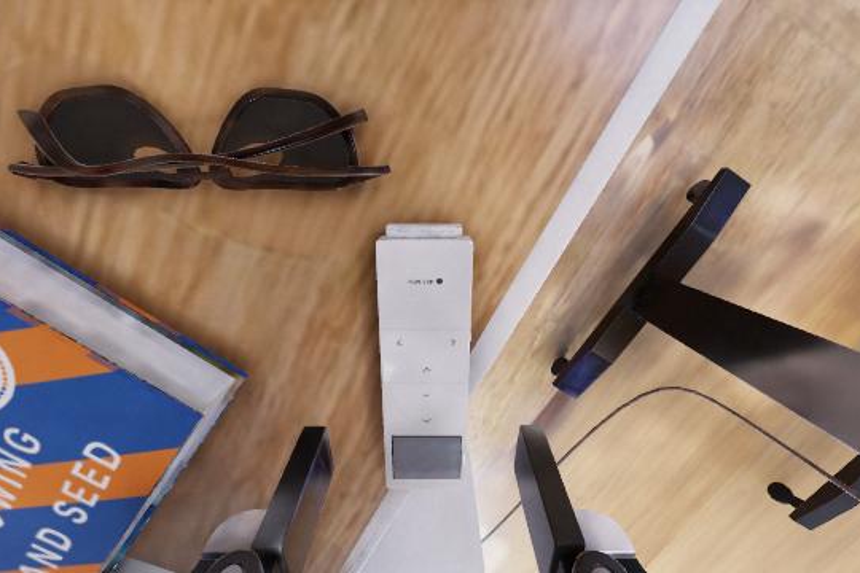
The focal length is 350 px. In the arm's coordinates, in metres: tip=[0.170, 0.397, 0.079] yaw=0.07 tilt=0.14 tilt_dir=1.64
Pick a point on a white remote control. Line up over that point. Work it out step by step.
White remote control: at (435, 406)
Where the gripper would land: (425, 376)
Gap right in the picture: about 0.005 m
Gap up in the picture: about -0.016 m
Picture right, in the arm's axes = (cos(yaw), sin(yaw)) = (cos(0.07), sin(0.07)) = (0.998, 0.070)
Picture up, in the arm's axes = (-sin(yaw), cos(yaw)) = (-0.070, 0.998)
Move = gap right * picture right + gap up * picture up = 0.005 * (0.998, 0.070) + (-0.016) * (-0.070, 0.998) = (0.006, -0.016) m
New position = tip + move = (0.170, 0.397) + (0.006, -0.016) = (0.176, 0.381) m
Distance to move = sqrt(0.006^2 + (-0.016)^2) = 0.017 m
Lined up already (within 0.02 m)? 0.017 < 0.02, so yes
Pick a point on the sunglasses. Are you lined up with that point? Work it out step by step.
Sunglasses: at (75, 156)
Where the gripper would land: (425, 376)
Gap right in the picture: about -0.148 m
Gap up in the picture: about 0.097 m
Picture right, in the arm's axes = (cos(yaw), sin(yaw)) = (cos(0.07), sin(0.07)) = (0.998, 0.070)
Picture up, in the arm's axes = (-sin(yaw), cos(yaw)) = (-0.070, 0.998)
Move = gap right * picture right + gap up * picture up = -0.148 * (0.998, 0.070) + 0.097 * (-0.070, 0.998) = (-0.154, 0.086) m
New position = tip + move = (0.170, 0.397) + (-0.154, 0.086) = (0.016, 0.483) m
Distance to move = sqrt((-0.154)^2 + 0.086^2) = 0.176 m
Lined up (within 0.02 m)? 0.176 >= 0.02, so no
